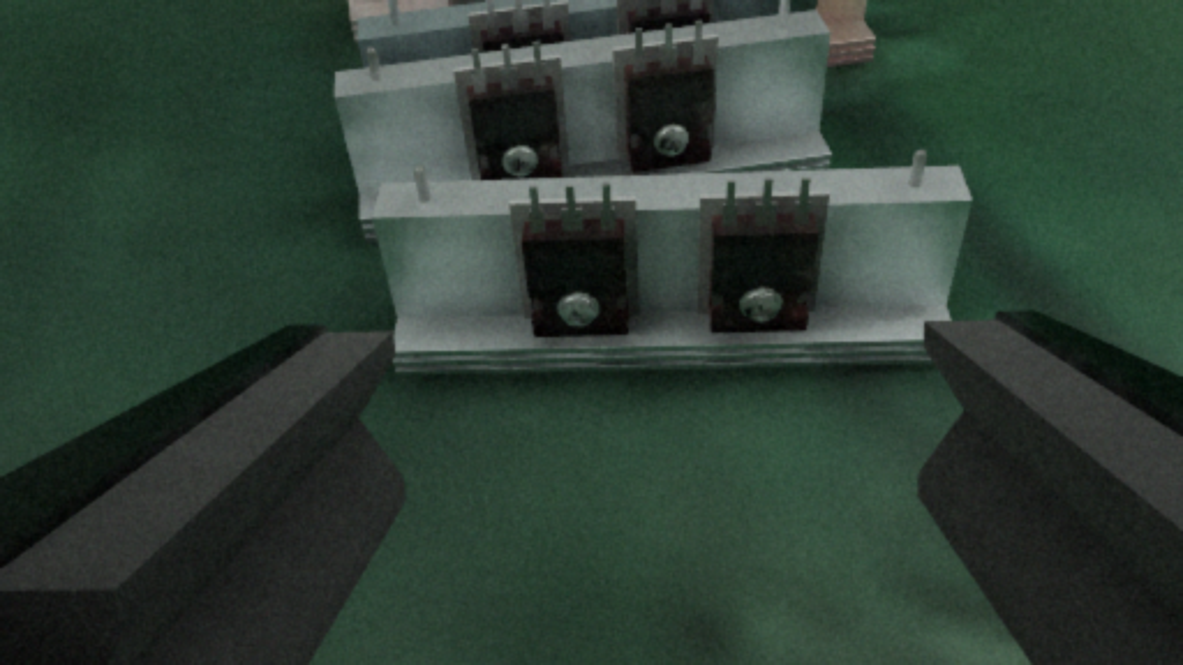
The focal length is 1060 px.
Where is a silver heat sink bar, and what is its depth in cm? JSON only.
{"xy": [567, 243], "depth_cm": 16.3}
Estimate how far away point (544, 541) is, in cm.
15.7
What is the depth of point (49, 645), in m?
0.06
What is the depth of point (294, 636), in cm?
8.1
